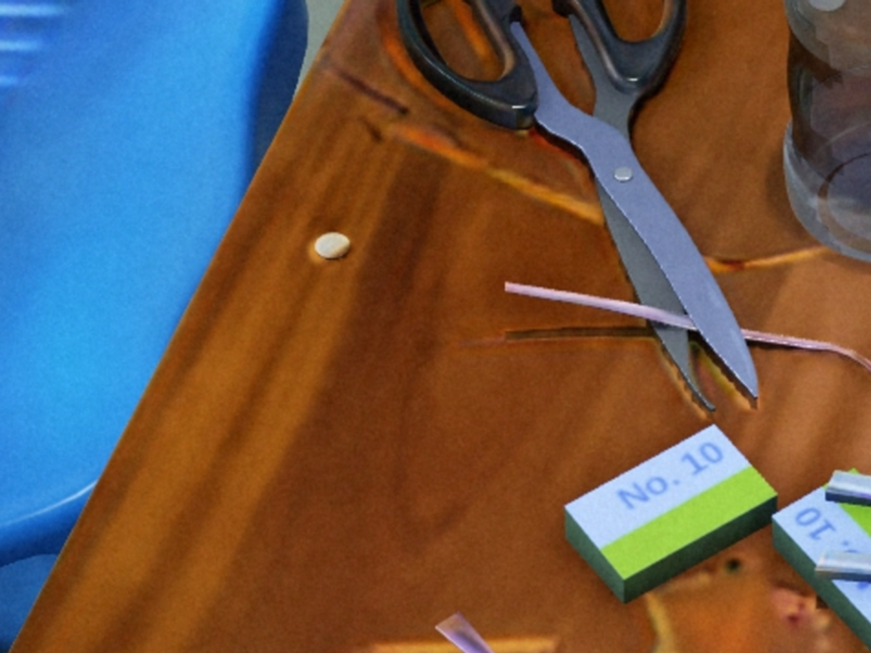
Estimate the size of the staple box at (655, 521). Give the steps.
Actual span ≈ 5.5 cm
Edges: (585, 560), (753, 467)
Apparent span = √((753 − 585)² + (560 − 467)²) = 192 px
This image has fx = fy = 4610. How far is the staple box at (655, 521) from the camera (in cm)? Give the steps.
Distance from the camera = focal length × actual span / apparent span = 4610 × 5.5 / 192 = 132.1 cm
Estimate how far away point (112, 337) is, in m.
1.854
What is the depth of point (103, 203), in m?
1.910
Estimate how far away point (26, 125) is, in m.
1.943
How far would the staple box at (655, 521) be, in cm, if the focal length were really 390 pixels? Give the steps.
Distance from the camera = focal length × actual span / apparent span = 390 × 5.5 / 192 = 11.2 cm
